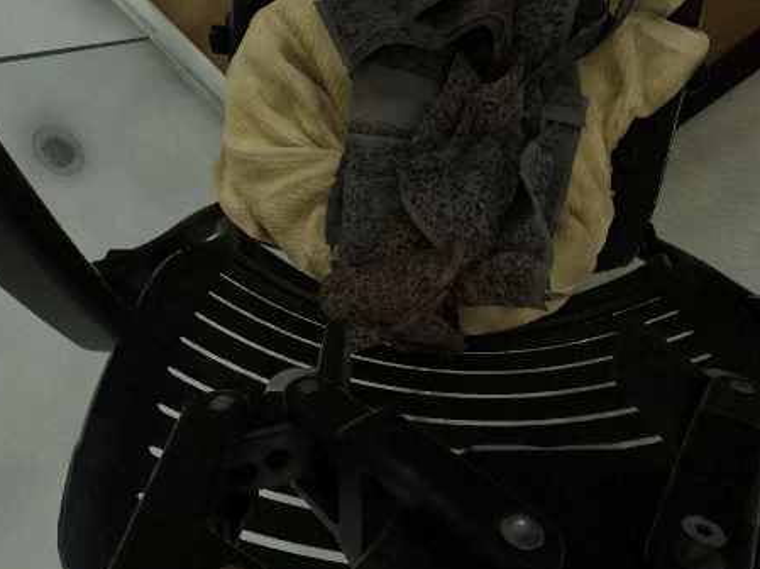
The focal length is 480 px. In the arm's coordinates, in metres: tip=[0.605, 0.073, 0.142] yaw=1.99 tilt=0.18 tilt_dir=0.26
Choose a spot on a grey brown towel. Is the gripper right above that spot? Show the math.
Grey brown towel: at (468, 90)
Where the gripper would land: (438, 171)
Gap right in the picture ≈ 0.020 m
Gap up in the picture ≈ 0.046 m
Picture right, in the arm's axes = (cos(yaw), sin(yaw)) = (cos(1.99), sin(1.99)) = (-0.407, 0.913)
Picture up, in the arm's axes = (-sin(yaw), cos(yaw)) = (-0.913, -0.407)
Move = gap right × picture right + gap up × picture up = 0.020 × (-0.407, 0.913) + 0.046 × (-0.913, -0.407) = (-0.050, 0.000) m
Goal = tip + move = (0.605, 0.073) + (-0.050, 0.000) = (0.555, 0.073) m
Length of the move = √((-0.050)² + 0.000²) = 0.050 m
Lined up (within 0.02 m)? 0.050 ≥ 0.02, so no
